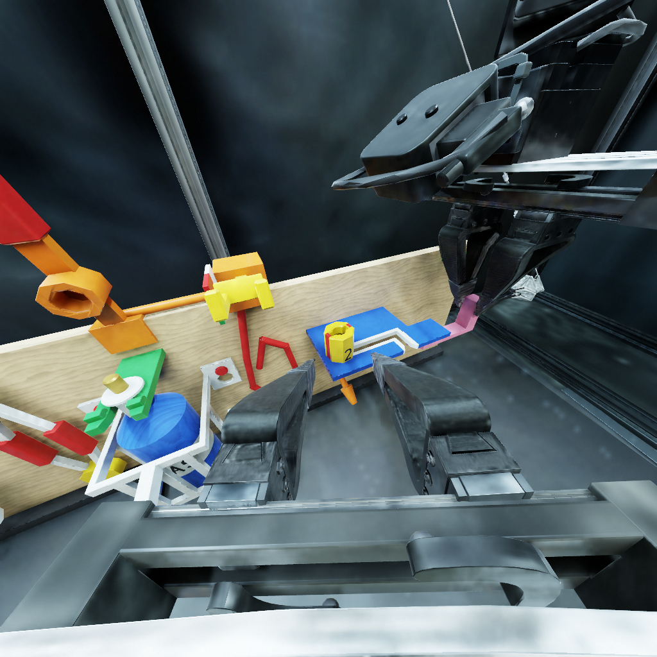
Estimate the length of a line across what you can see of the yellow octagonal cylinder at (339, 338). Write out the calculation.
Actual size ≈ 3.5 cm
Edges: (339, 321), (339, 362)
Size in pixels = 362 − 321 = 41 px
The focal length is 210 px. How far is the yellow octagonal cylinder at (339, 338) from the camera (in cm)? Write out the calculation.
Distance from the camera = focal length × actual size / size in pixels = 210 × 3.5 / 41 = 17.9 cm
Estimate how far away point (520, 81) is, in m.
0.09
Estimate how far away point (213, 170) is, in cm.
23.0
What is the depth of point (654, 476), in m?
0.20
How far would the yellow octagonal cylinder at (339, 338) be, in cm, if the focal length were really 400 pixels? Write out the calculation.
Distance from the camera = focal length × actual size / size in pixels = 400 × 3.5 / 41 = 34.1 cm
